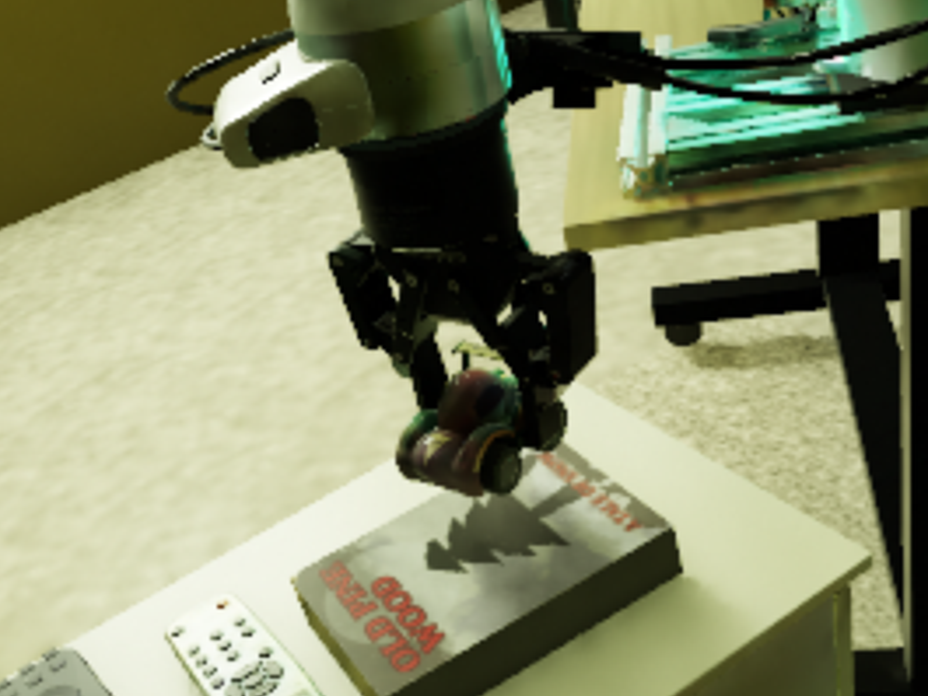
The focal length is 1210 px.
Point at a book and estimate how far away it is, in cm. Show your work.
Position in the image: (509, 575)
Edge pixels: (339, 664), (624, 489)
Size in pixels = √((624 − 339)² + (664 − 489)²) = 334 px
Physical size ≈ 17.3 cm
Depth = focal length × physical size ÷ size in pixels = 1210 × 17.3 ÷ 334 = 62.7 cm
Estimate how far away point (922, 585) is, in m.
1.18
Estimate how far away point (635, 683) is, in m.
0.56
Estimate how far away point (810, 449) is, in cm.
179.3
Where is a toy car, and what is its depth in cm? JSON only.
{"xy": [467, 417], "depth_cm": 59.7}
